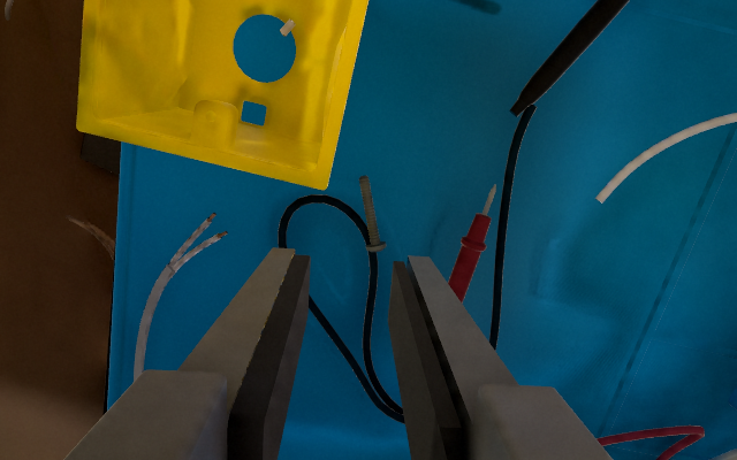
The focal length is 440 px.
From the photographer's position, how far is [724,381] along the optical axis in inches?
7.39

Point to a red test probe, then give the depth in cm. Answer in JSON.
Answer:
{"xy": [463, 262], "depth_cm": 16.8}

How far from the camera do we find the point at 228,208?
0.173 metres

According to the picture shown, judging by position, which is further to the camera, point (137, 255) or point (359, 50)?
point (137, 255)

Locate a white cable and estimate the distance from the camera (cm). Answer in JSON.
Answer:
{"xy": [151, 306], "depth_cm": 18.0}

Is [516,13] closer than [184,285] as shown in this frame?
Yes

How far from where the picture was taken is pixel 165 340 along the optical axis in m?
0.189

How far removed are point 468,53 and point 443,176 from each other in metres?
0.044

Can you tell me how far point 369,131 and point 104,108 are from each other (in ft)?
0.276

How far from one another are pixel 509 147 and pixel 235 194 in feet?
0.346

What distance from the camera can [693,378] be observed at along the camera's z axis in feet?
0.616

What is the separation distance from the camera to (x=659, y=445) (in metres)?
0.197

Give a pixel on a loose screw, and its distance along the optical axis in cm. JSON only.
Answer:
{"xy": [365, 191], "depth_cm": 16.4}

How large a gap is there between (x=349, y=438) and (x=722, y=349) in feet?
0.532

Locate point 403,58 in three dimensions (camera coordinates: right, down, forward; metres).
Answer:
(0.012, -0.061, 0.157)

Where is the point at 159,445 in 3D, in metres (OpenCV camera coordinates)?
(-0.013, 0.014, 0.028)

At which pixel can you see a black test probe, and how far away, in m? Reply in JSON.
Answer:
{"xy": [586, 28], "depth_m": 0.144}

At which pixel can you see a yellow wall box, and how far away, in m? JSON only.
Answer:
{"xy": [190, 97], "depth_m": 0.160}

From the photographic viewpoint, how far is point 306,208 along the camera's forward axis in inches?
6.79

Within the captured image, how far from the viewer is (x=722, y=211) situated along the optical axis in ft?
0.552

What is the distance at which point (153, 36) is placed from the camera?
13.5 centimetres
